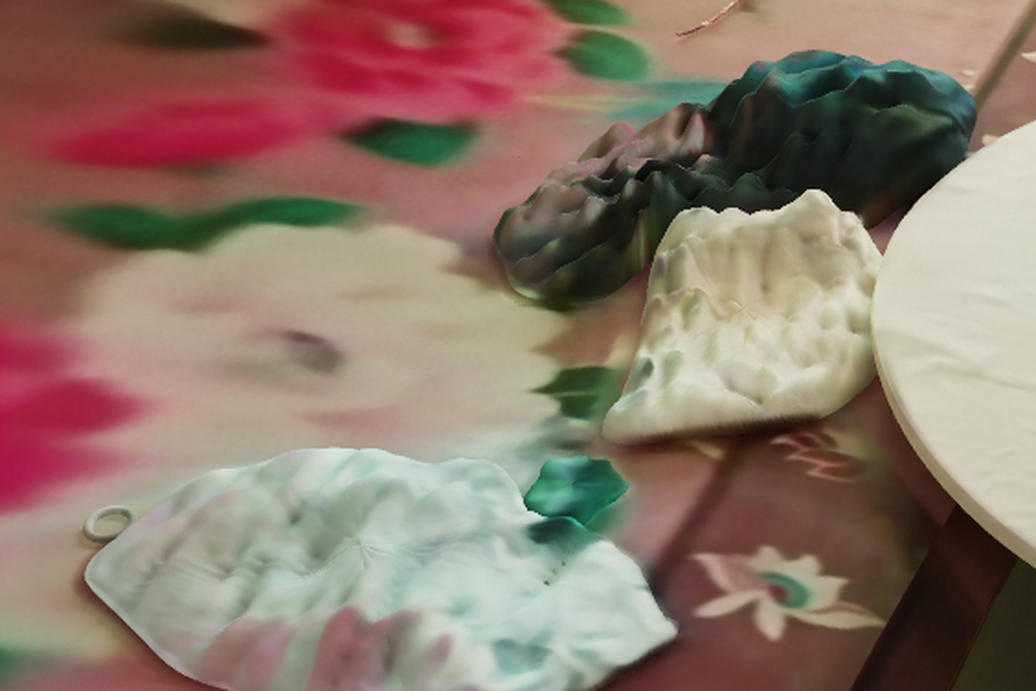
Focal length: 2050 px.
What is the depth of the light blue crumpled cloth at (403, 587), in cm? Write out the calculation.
Real span ~ 48.7 cm
Edges: (90, 587), (648, 587)
Span in the image = 648 - 90 = 558 px
Distance from the camera = focal length * real span / span in the image = 2050 * 48.7 / 558 = 178.9 cm
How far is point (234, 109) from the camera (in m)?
2.478
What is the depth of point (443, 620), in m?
1.660
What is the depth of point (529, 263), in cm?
211.0
